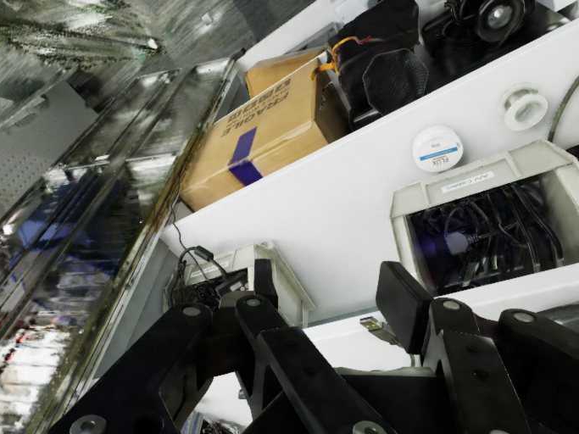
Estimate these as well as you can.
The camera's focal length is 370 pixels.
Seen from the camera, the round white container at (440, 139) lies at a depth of 476 millimetres.
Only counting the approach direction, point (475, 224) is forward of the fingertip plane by 340 millimetres.
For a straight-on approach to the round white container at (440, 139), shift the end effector 213 millimetres right and 36 millimetres up.
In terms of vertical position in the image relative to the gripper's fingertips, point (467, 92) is further up.
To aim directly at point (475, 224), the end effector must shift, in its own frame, down.
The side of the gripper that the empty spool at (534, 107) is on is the right.
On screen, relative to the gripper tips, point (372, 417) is lower.
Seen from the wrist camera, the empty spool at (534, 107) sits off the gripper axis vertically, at 75 millimetres up.
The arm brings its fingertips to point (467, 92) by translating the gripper 238 millimetres right, 92 millimetres up and 346 millimetres forward.
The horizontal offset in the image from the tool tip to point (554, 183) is 328 millimetres right.
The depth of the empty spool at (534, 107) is 433 millimetres.
